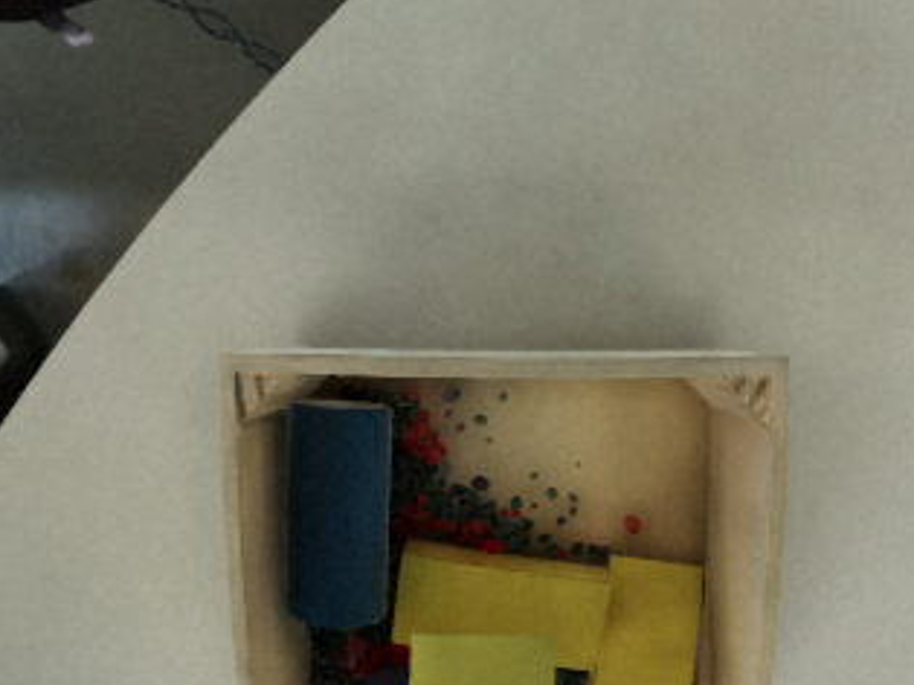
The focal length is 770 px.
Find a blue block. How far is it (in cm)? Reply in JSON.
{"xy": [358, 544], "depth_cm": 19.1}
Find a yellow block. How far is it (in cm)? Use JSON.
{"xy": [631, 654], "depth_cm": 20.2}
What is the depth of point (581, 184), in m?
0.234
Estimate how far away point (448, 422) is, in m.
0.222
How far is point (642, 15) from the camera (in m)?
0.238
